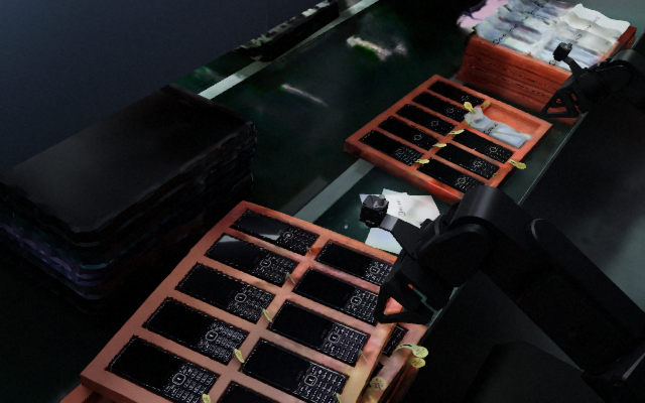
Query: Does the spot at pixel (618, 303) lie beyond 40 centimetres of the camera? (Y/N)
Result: Y
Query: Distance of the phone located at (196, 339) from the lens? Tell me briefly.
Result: 89.7 centimetres.
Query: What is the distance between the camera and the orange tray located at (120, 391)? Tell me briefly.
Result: 82.8 centimetres or so.
